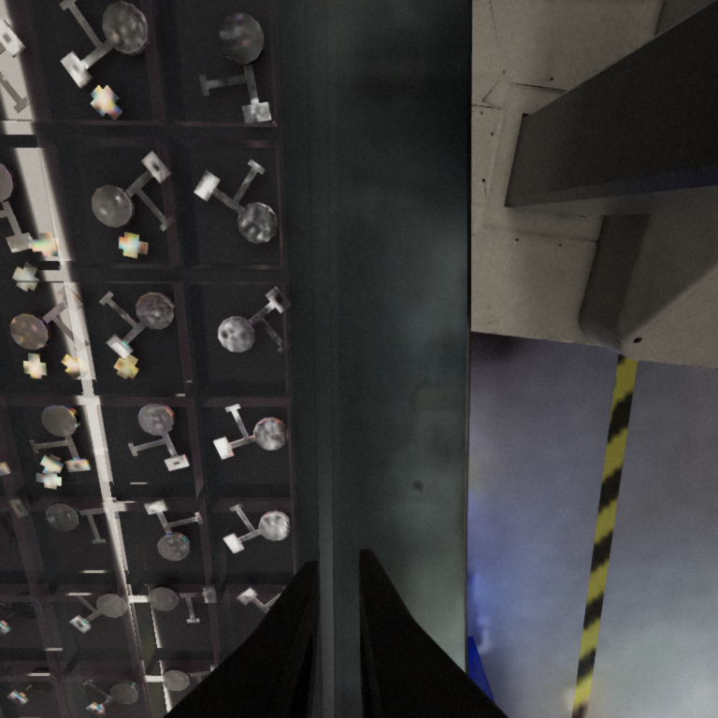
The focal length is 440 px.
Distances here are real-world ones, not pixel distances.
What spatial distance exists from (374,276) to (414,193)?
30 millimetres

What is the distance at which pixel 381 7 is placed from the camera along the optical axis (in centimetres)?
12.7

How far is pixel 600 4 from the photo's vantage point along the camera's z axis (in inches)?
22.10

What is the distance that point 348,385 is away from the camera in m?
0.162

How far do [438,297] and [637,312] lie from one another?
0.522 m

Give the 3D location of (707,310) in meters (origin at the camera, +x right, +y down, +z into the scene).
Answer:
(0.417, -0.058, 0.523)

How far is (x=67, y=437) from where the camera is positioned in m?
0.162

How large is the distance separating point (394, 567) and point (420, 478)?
4.5cm

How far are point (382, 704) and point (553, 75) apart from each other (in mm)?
725

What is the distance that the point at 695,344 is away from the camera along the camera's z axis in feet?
1.863

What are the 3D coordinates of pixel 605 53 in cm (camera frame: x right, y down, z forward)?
(32.6, -40.4, 57.7)

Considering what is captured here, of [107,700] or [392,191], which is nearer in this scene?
[392,191]

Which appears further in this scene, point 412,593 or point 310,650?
point 412,593

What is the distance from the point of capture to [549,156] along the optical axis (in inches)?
19.69

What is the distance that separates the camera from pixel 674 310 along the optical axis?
1.724ft

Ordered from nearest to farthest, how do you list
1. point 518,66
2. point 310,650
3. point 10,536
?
point 310,650, point 10,536, point 518,66

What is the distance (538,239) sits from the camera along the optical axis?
2.120 feet
